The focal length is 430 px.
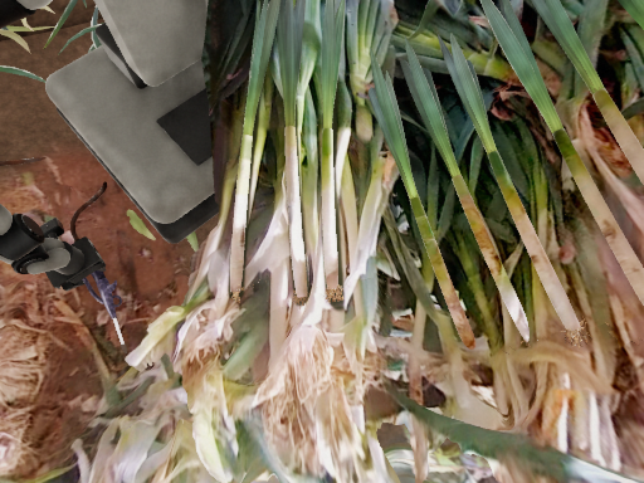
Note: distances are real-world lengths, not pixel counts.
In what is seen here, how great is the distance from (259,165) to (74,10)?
105.1 cm

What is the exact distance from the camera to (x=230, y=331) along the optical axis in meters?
0.650

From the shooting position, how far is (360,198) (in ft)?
2.245

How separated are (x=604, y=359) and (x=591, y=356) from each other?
0.56 inches

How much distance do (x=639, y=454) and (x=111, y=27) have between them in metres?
0.997

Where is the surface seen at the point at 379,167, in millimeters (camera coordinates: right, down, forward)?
(92, -118, 686)

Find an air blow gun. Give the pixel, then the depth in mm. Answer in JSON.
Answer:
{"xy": [103, 283], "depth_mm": 939}

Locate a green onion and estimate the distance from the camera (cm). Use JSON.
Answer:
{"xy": [263, 33], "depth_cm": 65.1}

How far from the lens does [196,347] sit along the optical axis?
641mm

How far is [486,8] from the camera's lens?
0.661 m

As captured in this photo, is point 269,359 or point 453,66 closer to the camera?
point 269,359

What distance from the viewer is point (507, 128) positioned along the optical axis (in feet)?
2.157

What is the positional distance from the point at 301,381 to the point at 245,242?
23.2 centimetres

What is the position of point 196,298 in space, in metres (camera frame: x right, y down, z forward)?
(-0.196, 0.090, 0.669)

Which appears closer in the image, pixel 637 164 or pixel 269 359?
pixel 637 164

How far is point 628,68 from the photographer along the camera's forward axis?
0.559m

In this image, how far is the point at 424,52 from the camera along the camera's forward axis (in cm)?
73.1

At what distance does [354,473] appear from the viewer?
24.27 inches
